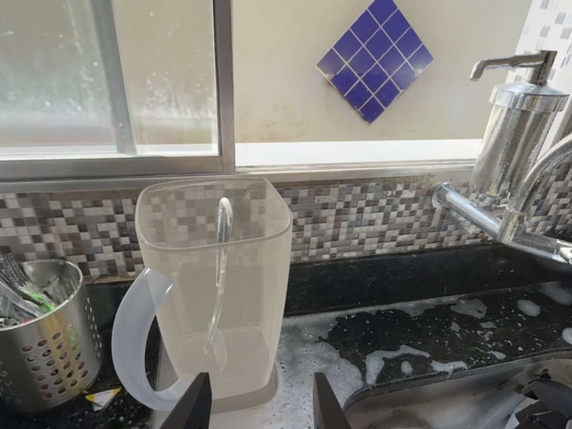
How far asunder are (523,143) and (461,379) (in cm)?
34.8

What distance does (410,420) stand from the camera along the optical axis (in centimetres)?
52.0

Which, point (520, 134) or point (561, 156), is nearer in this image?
point (561, 156)

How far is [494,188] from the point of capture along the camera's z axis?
42.7cm

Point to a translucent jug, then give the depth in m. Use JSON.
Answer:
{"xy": [227, 301], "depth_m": 0.319}

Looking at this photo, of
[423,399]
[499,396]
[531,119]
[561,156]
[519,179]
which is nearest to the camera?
[561,156]

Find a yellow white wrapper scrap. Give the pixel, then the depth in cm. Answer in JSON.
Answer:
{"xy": [105, 398], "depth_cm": 40.2}

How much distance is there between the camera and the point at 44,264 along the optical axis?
0.411m

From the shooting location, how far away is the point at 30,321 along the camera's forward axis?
1.070 ft

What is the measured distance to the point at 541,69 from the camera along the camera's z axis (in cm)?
37.1

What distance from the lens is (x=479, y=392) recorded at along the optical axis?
53.7cm

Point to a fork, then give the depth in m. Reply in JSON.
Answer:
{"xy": [25, 287], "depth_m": 0.391}

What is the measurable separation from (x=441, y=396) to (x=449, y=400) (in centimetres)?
2.1

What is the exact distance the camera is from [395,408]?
1.644ft

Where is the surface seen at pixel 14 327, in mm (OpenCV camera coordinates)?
(-255, 107, 320)

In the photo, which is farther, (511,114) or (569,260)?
(511,114)

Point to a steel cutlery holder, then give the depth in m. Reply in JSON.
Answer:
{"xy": [34, 380], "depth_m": 0.360}

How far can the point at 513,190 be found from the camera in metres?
0.422

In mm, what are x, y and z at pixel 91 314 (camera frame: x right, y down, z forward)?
(-234, 120, 409)

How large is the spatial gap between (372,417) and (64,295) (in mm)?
454

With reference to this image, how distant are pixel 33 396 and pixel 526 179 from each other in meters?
0.589

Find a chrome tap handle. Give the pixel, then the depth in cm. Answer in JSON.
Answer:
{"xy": [565, 250], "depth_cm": 37.7}
